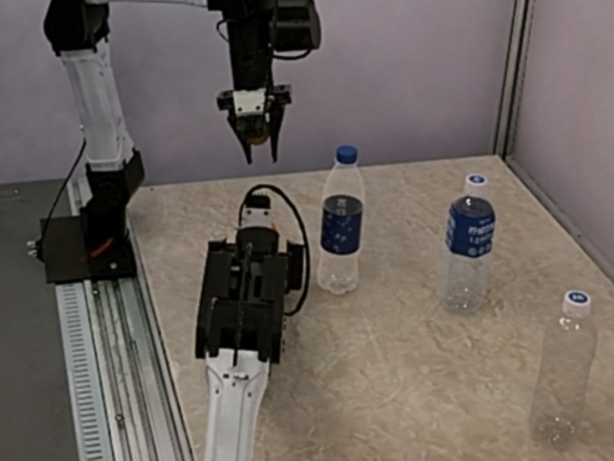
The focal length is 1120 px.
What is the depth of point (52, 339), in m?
1.536
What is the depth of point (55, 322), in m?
1.571
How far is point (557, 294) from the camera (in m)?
1.691
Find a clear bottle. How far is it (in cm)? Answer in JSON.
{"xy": [471, 248], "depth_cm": 158.6}
